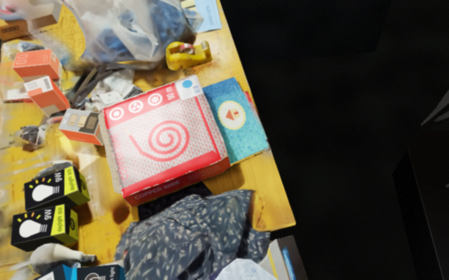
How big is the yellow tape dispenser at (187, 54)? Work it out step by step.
Physical size: about 10.5 cm
Edges: (166, 57), (210, 51)
Size in the image = sqrt((210 - 166)^2 + (57 - 51)^2) = 44 px
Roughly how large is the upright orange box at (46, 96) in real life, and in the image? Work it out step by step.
Physical size: about 8.8 cm
Edges: (33, 79), (58, 111)
Size in the image = sqrt((58 - 33)^2 + (111 - 79)^2) = 41 px
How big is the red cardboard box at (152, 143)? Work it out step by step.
Physical size: about 23.3 cm
Edges: (107, 160), (215, 121)
Size in the image = sqrt((215 - 107)^2 + (160 - 121)^2) = 115 px
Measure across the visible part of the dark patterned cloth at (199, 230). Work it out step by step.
Physical size: about 26.6 cm
Edges: (128, 230), (270, 230)
Size in the image = 270 - 128 = 142 px
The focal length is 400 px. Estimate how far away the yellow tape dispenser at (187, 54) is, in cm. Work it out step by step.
Distance = focal length * physical size / size in the image = 400 * 10.5 / 44 = 95.5 cm
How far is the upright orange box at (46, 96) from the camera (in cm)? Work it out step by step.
Distance = focal length * physical size / size in the image = 400 * 8.8 / 41 = 85.9 cm
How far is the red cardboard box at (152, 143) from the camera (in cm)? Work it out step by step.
Distance = focal length * physical size / size in the image = 400 * 23.3 / 115 = 81.0 cm
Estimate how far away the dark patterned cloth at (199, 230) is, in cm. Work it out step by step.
Distance = focal length * physical size / size in the image = 400 * 26.6 / 142 = 74.9 cm
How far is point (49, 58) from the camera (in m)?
0.958
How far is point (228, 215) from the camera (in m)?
0.729
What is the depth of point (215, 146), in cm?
79.3
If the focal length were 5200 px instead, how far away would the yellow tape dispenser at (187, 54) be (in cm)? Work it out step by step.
Distance = focal length * physical size / size in the image = 5200 * 10.5 / 44 = 1240.9 cm
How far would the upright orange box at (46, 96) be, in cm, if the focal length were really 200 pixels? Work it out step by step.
Distance = focal length * physical size / size in the image = 200 * 8.8 / 41 = 42.9 cm
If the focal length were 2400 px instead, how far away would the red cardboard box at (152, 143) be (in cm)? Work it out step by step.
Distance = focal length * physical size / size in the image = 2400 * 23.3 / 115 = 486.3 cm
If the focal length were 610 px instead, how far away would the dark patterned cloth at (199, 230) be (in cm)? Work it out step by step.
Distance = focal length * physical size / size in the image = 610 * 26.6 / 142 = 114.3 cm
